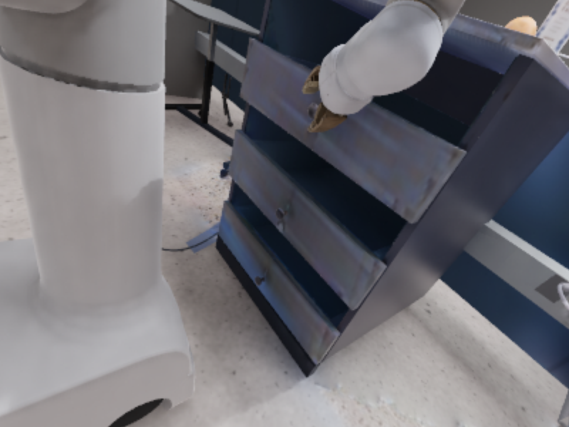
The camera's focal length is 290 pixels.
### Range to the plastic bottle at (x=556, y=29), in centimetres? No need to be exact.
roughly 60 cm

### Give the depth of the table at (x=209, y=76) relative to the camera. Measure in centimetres. No need to be exact.
roughly 179 cm

### From where this photo was taken, how far away is the point at (x=84, y=175), in centimetres? No need to be exact.
roughly 36 cm

### Estimate the distance that separates the table at (x=209, y=76) and the plastic bottle at (x=556, y=29). Measure in centimetres. No need to be exact.
roughly 157 cm

### farther from camera: the point at (x=316, y=97) or the point at (x=171, y=380)?
the point at (x=316, y=97)

